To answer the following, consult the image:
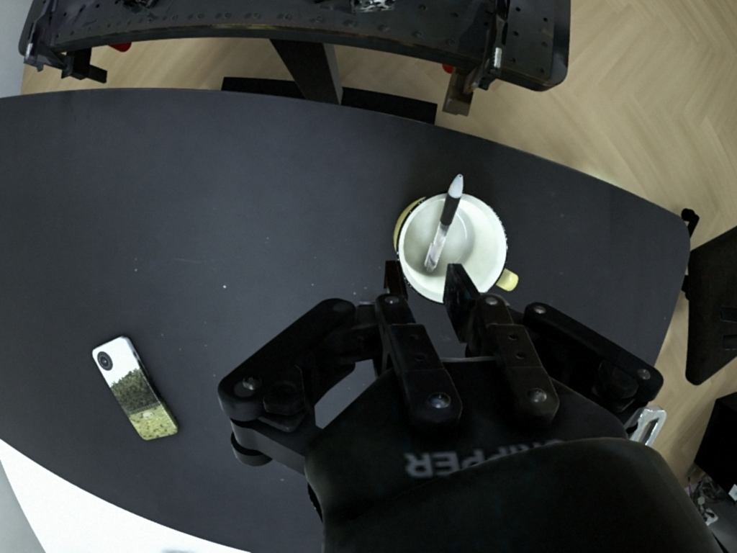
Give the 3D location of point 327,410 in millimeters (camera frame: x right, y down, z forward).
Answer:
(-50, 161, 414)

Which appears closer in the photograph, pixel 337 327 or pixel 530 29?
pixel 337 327

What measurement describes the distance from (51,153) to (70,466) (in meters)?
0.552

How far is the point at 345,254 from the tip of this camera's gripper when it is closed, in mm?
205

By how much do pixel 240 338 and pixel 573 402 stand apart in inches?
14.60

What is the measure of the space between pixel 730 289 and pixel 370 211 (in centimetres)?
109.2

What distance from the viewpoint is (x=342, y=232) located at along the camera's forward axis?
0.368 metres

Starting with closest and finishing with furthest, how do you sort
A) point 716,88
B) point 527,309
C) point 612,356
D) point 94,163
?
point 612,356
point 527,309
point 94,163
point 716,88

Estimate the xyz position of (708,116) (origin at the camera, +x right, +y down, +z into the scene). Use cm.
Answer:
(151.6, -71.4, 99.3)

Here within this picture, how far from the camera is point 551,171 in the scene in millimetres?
355

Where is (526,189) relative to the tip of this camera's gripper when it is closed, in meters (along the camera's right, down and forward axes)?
(0.145, -0.096, 0.184)

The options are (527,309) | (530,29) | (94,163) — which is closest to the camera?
(527,309)

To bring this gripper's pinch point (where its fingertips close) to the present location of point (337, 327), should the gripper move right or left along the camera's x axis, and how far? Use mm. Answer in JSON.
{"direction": "left", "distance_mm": 36}

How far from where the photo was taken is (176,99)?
1.085 feet

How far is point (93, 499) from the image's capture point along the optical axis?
495 millimetres

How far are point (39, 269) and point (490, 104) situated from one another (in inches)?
47.13

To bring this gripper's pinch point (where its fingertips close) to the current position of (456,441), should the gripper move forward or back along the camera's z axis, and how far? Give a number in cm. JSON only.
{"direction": "back", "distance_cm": 10.1}

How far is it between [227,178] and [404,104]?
2.600ft

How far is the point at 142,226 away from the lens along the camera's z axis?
0.361 m

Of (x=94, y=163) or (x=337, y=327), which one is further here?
(x=94, y=163)

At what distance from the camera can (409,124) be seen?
0.344m

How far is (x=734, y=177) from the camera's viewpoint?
105.1cm

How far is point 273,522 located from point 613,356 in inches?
22.00

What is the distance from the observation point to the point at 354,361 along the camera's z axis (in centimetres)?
12.7

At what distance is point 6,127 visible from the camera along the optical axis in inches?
12.55

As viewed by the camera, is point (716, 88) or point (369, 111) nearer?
point (369, 111)

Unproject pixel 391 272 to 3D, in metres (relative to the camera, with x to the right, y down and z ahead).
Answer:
(0.010, -0.002, 0.156)
